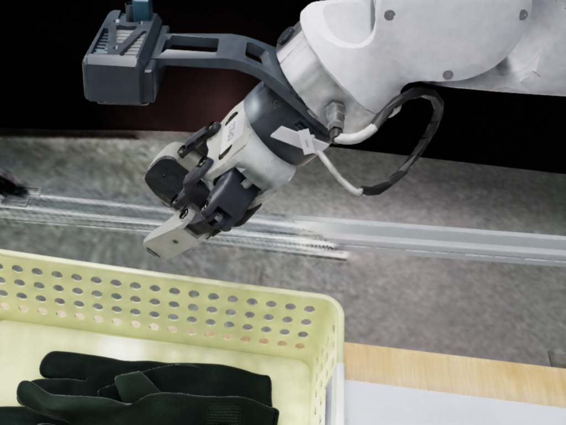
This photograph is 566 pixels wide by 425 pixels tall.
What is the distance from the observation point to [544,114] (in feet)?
4.486

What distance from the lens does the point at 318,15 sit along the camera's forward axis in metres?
0.402

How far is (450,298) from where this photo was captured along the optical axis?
1481 millimetres

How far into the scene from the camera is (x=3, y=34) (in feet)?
4.197

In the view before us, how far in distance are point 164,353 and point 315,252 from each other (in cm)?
96.2

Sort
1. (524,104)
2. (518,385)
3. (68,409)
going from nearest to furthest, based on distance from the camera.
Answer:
(68,409)
(518,385)
(524,104)

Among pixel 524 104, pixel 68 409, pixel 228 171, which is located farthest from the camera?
pixel 524 104

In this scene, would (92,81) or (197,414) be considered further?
(197,414)

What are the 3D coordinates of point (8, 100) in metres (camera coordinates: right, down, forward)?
(-0.530, -0.215, 1.380)

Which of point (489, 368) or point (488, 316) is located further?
point (488, 316)

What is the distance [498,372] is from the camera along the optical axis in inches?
25.16

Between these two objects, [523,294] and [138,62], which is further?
[523,294]

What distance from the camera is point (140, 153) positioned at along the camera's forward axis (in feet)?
5.481

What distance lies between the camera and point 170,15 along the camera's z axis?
1.228m

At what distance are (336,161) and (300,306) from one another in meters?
1.216

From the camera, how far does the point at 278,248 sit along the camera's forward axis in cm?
151.8

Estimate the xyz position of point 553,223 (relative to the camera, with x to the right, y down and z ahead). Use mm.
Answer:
(635, 25, 1682)

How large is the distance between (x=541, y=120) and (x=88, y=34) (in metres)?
0.863

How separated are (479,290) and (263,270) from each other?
457 millimetres

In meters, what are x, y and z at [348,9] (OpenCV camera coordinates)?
(0.040, -0.123, 0.435)

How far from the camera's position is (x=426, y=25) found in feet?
1.161

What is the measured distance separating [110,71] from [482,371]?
0.430m

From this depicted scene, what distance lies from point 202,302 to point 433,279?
3.407 ft
